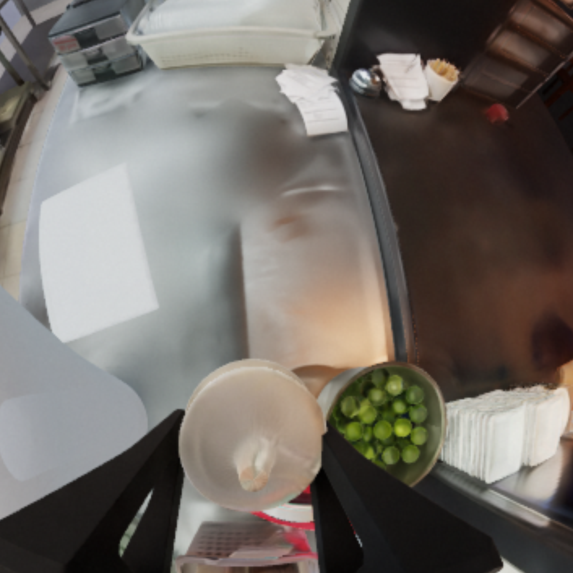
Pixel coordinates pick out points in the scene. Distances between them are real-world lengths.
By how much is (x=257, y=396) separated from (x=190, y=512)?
415 millimetres

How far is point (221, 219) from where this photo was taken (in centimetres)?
45.0

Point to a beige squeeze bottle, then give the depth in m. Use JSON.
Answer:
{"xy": [268, 414], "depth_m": 0.079}

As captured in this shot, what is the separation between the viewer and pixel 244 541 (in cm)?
28.6

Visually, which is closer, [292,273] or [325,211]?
[292,273]

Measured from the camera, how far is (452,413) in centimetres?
32.4

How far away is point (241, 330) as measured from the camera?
41.6 centimetres

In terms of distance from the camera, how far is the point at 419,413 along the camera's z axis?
0.330 metres

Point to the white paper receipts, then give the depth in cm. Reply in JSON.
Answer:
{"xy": [307, 91], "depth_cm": 49.5}

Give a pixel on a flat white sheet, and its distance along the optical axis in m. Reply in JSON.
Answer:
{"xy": [104, 221], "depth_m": 0.422}

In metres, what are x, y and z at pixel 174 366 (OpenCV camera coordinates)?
(-0.153, 0.108, 0.395)

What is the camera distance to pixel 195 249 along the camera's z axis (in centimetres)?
43.6

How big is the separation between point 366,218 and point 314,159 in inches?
5.15

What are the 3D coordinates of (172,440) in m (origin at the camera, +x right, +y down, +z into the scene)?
(-0.033, 0.045, 0.079)

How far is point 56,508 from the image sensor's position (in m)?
0.034

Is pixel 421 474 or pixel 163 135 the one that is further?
pixel 163 135

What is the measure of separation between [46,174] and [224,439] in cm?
62.9

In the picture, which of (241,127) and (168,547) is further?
(241,127)

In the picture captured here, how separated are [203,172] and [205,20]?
319 mm

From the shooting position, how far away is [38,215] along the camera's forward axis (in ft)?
1.385

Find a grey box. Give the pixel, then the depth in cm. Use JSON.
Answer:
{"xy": [80, 46], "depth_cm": 38.7}
